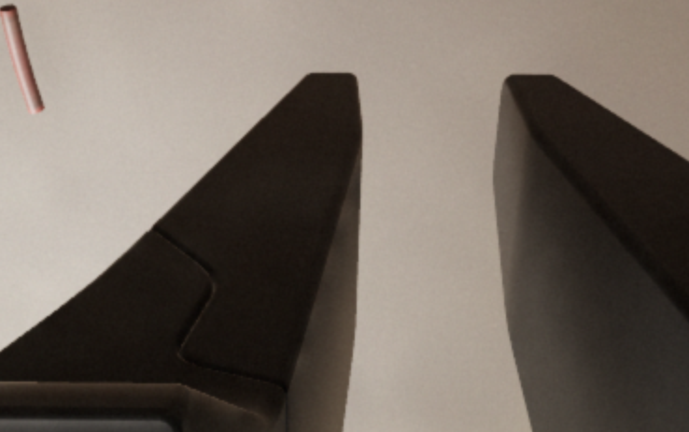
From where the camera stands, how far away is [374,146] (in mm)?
174

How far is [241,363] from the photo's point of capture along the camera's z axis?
0.06 meters

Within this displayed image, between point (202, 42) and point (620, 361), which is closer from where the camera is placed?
point (620, 361)

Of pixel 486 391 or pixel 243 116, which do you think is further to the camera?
pixel 486 391

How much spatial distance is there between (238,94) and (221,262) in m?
0.10

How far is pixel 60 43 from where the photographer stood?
6.60 inches

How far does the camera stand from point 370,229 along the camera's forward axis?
0.18 meters

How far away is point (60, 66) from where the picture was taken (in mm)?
169

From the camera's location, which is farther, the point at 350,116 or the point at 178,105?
the point at 178,105

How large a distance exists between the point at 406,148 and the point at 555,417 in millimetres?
86

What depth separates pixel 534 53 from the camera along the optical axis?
6.57 inches

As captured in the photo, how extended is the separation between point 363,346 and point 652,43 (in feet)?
0.20

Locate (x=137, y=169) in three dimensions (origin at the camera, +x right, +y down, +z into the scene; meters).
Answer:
(-0.028, -0.006, 0.177)

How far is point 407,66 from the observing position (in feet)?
0.55

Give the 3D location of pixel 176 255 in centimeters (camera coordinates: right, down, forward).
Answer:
(-0.9, 0.2, 7.2)

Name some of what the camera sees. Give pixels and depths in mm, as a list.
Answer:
- red offcut (25, 73): 165 mm

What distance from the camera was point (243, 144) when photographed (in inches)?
3.51

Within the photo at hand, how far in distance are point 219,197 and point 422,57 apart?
9.1 centimetres
